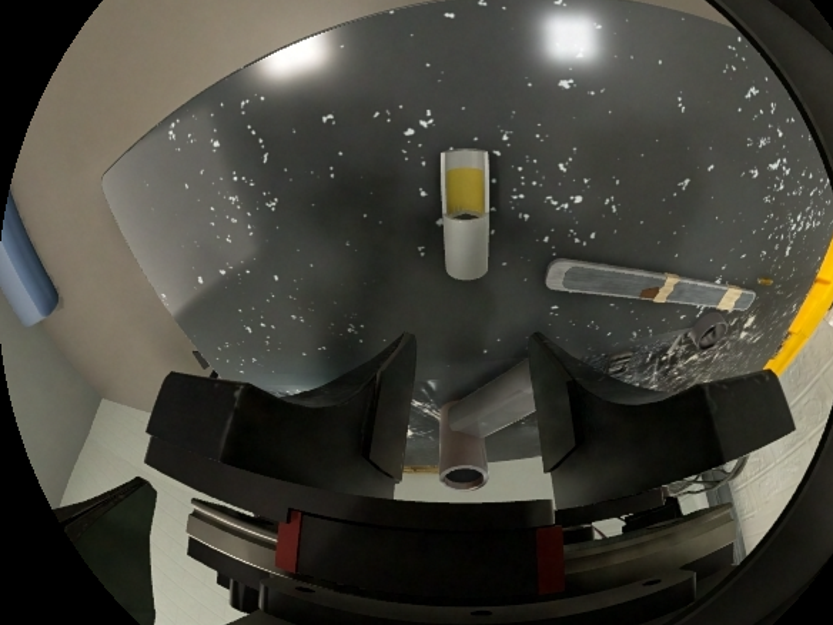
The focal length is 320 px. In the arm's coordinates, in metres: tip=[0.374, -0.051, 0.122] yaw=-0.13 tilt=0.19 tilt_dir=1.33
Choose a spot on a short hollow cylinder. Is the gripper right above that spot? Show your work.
Short hollow cylinder: pixel (471, 256)
Going straight down, the gripper lands at: (468, 277)
Error right in the image ≈ 0.001 m
Error up in the image ≈ 0.026 m
Image right, in the arm's axes = (cos(yaw), sin(yaw)) = (cos(-0.13), sin(-0.13)) = (0.992, -0.130)
Image up, in the arm's axes = (-sin(yaw), cos(yaw)) = (0.130, 0.992)
Move = error right × image right + error up × image up = 0.001 × (0.992, -0.130) + 0.026 × (0.130, 0.992) = (0.004, 0.026) m
Goal = tip + move = (0.374, -0.051) + (0.004, 0.026) = (0.378, -0.025) m
Length of the move = √(0.004² + 0.026²) = 0.026 m
Lined up (within 0.02 m)? 0.026 ≥ 0.02, so no
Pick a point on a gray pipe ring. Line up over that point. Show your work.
Gray pipe ring: pixel (709, 317)
Going straight down, the gripper lands at: (468, 277)
Error right in the image ≈ 0.191 m
Error up in the image ≈ -0.039 m
Image right, in the arm's axes = (cos(yaw), sin(yaw)) = (cos(-0.13), sin(-0.13)) = (0.992, -0.130)
Image up, in the arm's axes = (-sin(yaw), cos(yaw)) = (0.130, 0.992)
Move = error right × image right + error up × image up = 0.191 × (0.992, -0.130) + (-0.039) × (0.130, 0.992) = (0.184, -0.064) m
Goal = tip + move = (0.374, -0.051) + (0.184, -0.064) = (0.558, -0.115) m
Length of the move = √(0.184² + (-0.064)²) = 0.195 m
Lined up before moving (within 0.02 m)? 0.195 ≥ 0.02, so no
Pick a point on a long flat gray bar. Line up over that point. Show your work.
Long flat gray bar: pixel (681, 293)
Going straight down, the gripper lands at: (468, 277)
Error right in the image ≈ 0.145 m
Error up in the image ≈ -0.012 m
Image right, in the arm's axes = (cos(yaw), sin(yaw)) = (cos(-0.13), sin(-0.13)) = (0.992, -0.130)
Image up, in the arm's axes = (-sin(yaw), cos(yaw)) = (0.130, 0.992)
Move = error right × image right + error up × image up = 0.145 × (0.992, -0.130) + (-0.012) × (0.130, 0.992) = (0.142, -0.031) m
Goal = tip + move = (0.374, -0.051) + (0.142, -0.031) = (0.516, -0.082) m
Length of the move = √(0.142² + (-0.031)²) = 0.145 m
Lined up before moving (within 0.02 m)? 0.145 ≥ 0.02, so no
